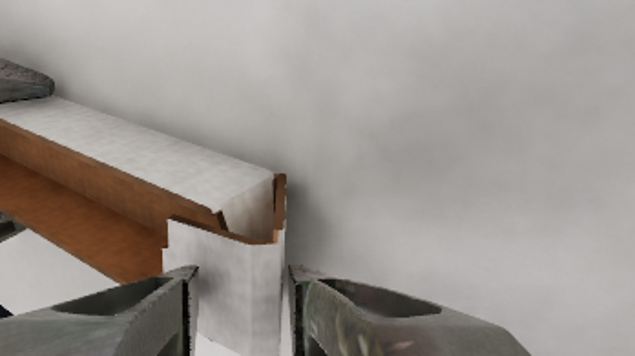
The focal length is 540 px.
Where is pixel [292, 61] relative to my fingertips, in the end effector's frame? 0.013 meters right; 0.056 meters up; 0.011 meters forward
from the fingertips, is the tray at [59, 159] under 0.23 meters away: Yep
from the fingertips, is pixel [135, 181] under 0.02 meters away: Nope
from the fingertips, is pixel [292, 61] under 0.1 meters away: Yep
